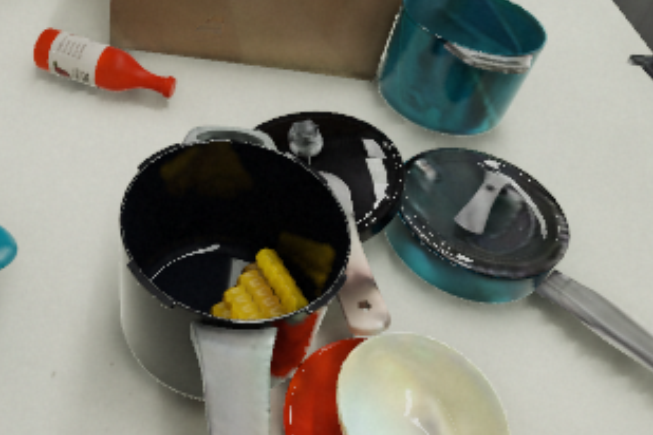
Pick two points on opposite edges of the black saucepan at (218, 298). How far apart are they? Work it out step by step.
Real size: about 9.8 cm
Opposite edges: (120, 261), (314, 335)
Apparent size = sqrt((314 - 120)^2 + (335 - 261)^2) = 208 px
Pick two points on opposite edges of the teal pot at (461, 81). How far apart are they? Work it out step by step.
Real size: about 11.0 cm
Opposite edges: (395, 23), (519, 92)
Apparent size = sqrt((519 - 395)^2 + (92 - 23)^2) = 142 px
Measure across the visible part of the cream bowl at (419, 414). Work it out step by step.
Real size: about 7.8 cm
Opposite edges: (338, 407), (504, 407)
Apparent size = 504 - 338 = 166 px
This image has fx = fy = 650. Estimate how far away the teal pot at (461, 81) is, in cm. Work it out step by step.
Distance from the camera = focal length * real size / apparent size = 650 * 11.0 / 142 = 50.4 cm
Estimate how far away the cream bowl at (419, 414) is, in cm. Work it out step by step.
Distance from the camera = focal length * real size / apparent size = 650 * 7.8 / 166 = 30.5 cm
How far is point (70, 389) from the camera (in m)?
0.32
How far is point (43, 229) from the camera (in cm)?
39.5
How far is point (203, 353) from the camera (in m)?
0.26
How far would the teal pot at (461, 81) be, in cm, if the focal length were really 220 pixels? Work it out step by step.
Distance from the camera = focal length * real size / apparent size = 220 * 11.0 / 142 = 17.0 cm
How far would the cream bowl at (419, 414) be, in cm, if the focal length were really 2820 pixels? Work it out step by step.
Distance from the camera = focal length * real size / apparent size = 2820 * 7.8 / 166 = 132.5 cm
